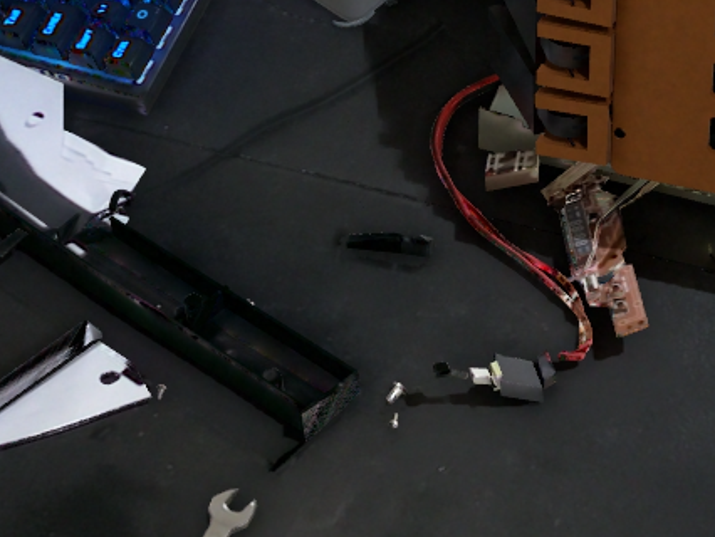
Prompt: How far is the white thin sheet located at (22, 151) from me, looking through this camera?
(A) 4.7 ft
(B) 36.9 ft
(C) 18.6 ft
(D) 9.3 ft
Response: (A)

Prompt: Is the dark grey block located at (516, 378) more distant from the camera than 6 ft?
(A) Yes
(B) No
Response: (B)

Prompt: Could you check if the surface at (697, 443) is closer to the camera than 2.2 ft?
(A) No
(B) Yes
Response: (A)

Prompt: The surface at (69, 361) is how far from the camera?
(A) 4.4 ft
(B) 6.5 ft
Response: (A)

Prompt: Any idea how far the surface at (395, 128) is from the dark grey block located at (516, 378)?
(A) 0.9 ft
(B) 0.6 ft
Response: (B)

